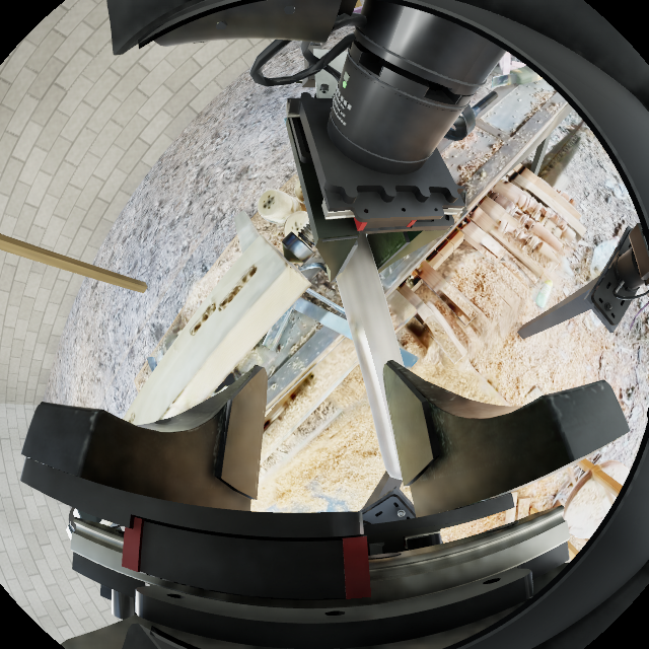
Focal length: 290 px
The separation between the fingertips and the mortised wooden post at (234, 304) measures 0.23 metres.
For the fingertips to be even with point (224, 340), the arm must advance 0.14 metres.
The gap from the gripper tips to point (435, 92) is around 0.13 metres.
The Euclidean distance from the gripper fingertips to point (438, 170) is 0.12 metres.
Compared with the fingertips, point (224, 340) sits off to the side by 0.12 metres left.
